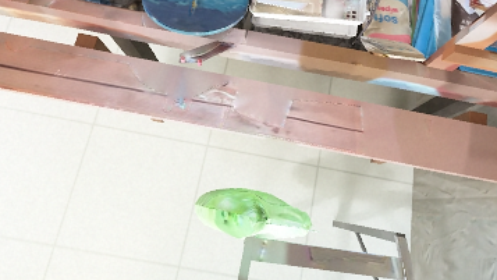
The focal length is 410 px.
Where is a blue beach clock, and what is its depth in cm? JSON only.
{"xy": [195, 11], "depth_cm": 76.3}
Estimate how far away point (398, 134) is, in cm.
79.6
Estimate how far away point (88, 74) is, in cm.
76.3
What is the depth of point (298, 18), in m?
0.750
